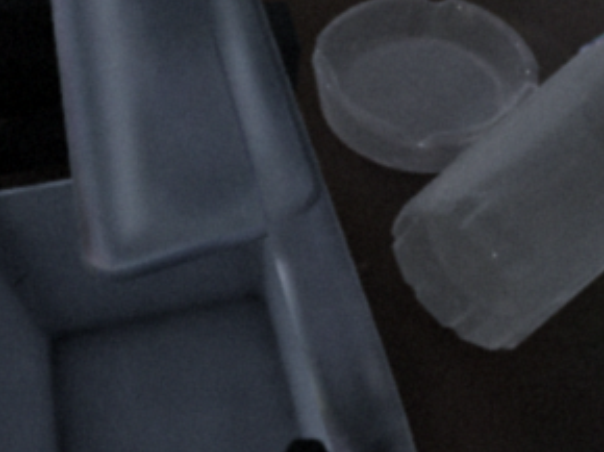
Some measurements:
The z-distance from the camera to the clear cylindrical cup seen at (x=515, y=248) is 230 mm.
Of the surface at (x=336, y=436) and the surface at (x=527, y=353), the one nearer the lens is the surface at (x=336, y=436).
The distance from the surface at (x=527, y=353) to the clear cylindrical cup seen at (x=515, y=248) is 63 mm.
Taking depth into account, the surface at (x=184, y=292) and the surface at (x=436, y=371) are 96 mm apart.
